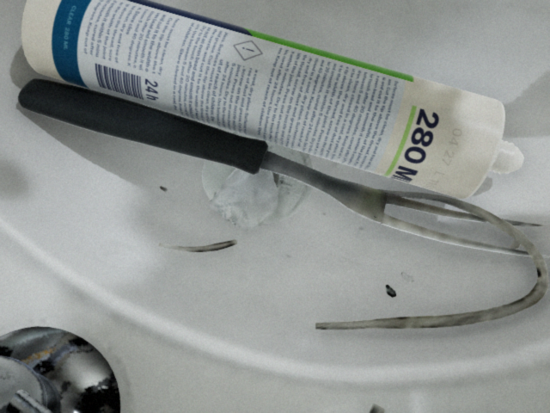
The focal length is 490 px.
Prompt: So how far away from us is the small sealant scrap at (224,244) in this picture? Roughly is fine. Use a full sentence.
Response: In this image, the depth of the small sealant scrap at (224,244) is roughly 10 inches.

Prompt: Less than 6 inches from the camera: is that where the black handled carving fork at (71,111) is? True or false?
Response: False.

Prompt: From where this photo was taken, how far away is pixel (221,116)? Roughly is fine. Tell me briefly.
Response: Looking through the camera, pixel (221,116) is about 9 inches away.

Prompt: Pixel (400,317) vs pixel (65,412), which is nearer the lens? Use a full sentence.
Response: Checking pixel (400,317) against pixel (65,412), the one with less depth is pixel (65,412).

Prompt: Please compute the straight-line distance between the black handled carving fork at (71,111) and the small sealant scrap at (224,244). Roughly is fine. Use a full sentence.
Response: The small sealant scrap at (224,244) lies at a distance from the black handled carving fork at (71,111) of about 4 inches.

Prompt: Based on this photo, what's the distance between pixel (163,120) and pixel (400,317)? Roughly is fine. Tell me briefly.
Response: Pixel (163,120) and pixel (400,317) are 5 inches apart.

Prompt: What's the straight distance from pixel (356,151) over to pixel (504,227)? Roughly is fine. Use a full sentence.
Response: Measured point to point, pixel (356,151) and pixel (504,227) are 3 inches apart.

